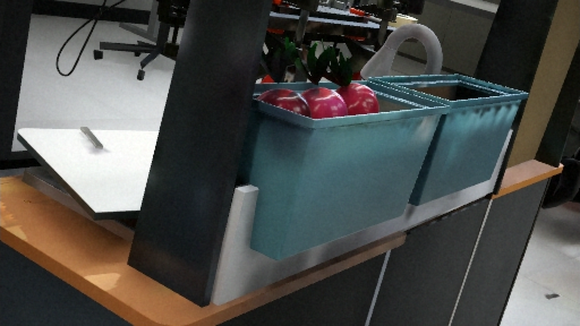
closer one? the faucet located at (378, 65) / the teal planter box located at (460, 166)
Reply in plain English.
The teal planter box is nearer.
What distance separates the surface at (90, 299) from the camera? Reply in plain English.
The surface at (90, 299) sits about 685mm away.
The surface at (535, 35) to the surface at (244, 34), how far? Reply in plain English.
Looks like 675mm.
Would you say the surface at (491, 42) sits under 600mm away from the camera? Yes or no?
No.
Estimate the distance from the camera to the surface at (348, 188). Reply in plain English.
I'd estimate 665mm.
